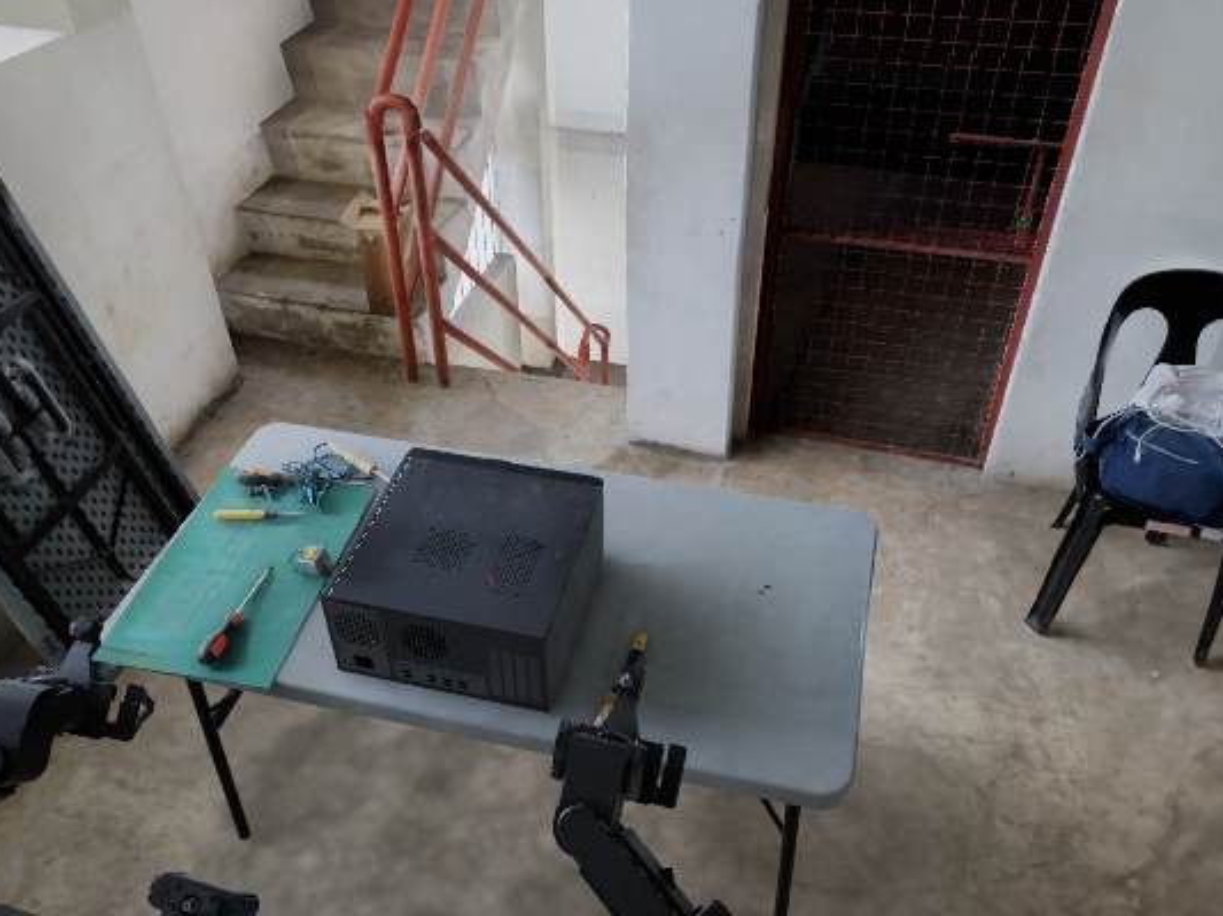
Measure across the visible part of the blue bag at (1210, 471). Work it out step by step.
Physical size ~ 19.5 cm
Edges: (1204, 527), (1214, 438)
Size in pixels = sqrt((1214 - 1204)**2 + (527 - 438)**2) = 90 px
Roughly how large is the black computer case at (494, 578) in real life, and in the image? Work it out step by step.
Physical size ~ 39.0 cm
Edges: (346, 548), (589, 598)
Size in pixels = sqrt((589 - 346)**2 + (598 - 548)**2) = 248 px
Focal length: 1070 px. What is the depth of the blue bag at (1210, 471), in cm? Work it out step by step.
Distance from the camera = focal length * physical size / size in pixels = 1070 * 19.5 / 90 = 231.8 cm
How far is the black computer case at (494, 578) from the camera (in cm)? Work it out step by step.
Distance from the camera = focal length * physical size / size in pixels = 1070 * 39.0 / 248 = 168.3 cm
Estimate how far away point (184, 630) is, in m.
1.733
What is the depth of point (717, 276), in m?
2.769
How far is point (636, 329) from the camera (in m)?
2.959
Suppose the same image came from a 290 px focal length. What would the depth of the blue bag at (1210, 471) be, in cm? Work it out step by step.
Distance from the camera = focal length * physical size / size in pixels = 290 * 19.5 / 90 = 62.8 cm
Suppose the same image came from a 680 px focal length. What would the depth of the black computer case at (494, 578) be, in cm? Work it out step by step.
Distance from the camera = focal length * physical size / size in pixels = 680 * 39.0 / 248 = 106.9 cm
